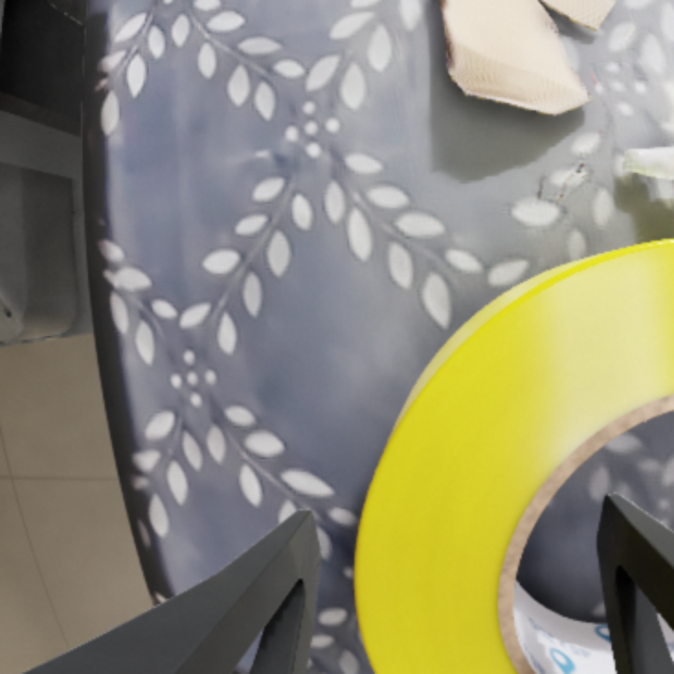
[INFO] Image-frame vertical shift to point the fingers at the spot at pixel (210, 324): Up.
[INFO] Image-frame vertical shift to point the fingers at the torn cardboard scrap at (493, 50): Up.
[INFO] Image-frame vertical shift to point the fingers at the spot at pixel (575, 573): Down.
